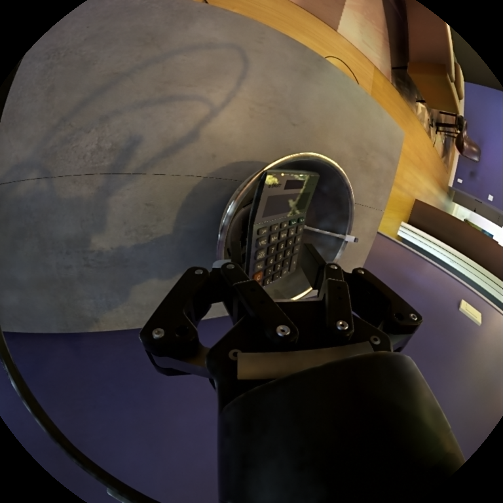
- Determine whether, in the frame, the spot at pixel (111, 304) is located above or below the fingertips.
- below
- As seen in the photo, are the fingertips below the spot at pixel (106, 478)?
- no
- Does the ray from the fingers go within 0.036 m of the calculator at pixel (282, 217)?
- yes
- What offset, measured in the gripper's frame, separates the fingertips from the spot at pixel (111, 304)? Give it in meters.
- left 0.206 m, down 0.092 m, forward 0.032 m
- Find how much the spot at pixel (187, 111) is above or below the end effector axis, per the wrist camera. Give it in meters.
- up 0.128 m
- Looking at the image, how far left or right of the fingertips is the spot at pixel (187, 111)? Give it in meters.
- left 0.078 m
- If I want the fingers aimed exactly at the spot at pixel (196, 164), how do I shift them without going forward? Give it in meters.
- left 0.072 m, up 0.068 m
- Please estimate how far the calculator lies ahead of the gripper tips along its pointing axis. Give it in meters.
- 0.057 m
